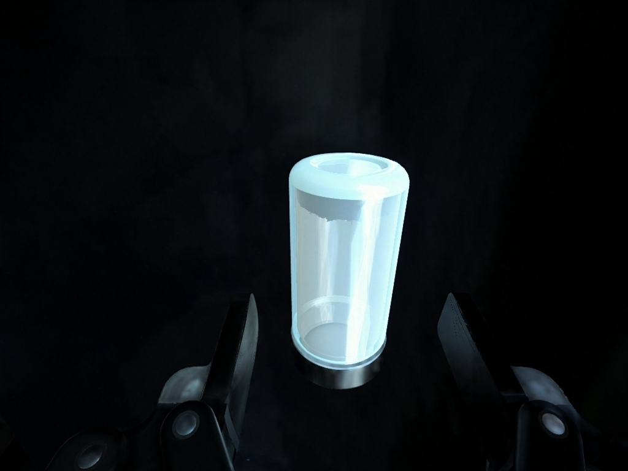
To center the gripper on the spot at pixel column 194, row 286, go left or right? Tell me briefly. Confirmed: left.
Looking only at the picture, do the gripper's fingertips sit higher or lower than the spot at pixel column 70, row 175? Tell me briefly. In the picture, the gripper's fingertips appear lower than the spot at pixel column 70, row 175.
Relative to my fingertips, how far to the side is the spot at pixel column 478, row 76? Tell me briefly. 5.0 cm right or so.
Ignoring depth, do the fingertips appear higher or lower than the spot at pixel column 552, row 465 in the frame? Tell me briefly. In the frame, the fingertips appear higher than the spot at pixel column 552, row 465.
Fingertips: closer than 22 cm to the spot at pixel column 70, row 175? Yes
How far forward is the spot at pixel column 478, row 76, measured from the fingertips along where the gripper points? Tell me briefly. Around 4.7 cm forward.
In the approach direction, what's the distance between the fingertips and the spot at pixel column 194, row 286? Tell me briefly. 3.1 cm.
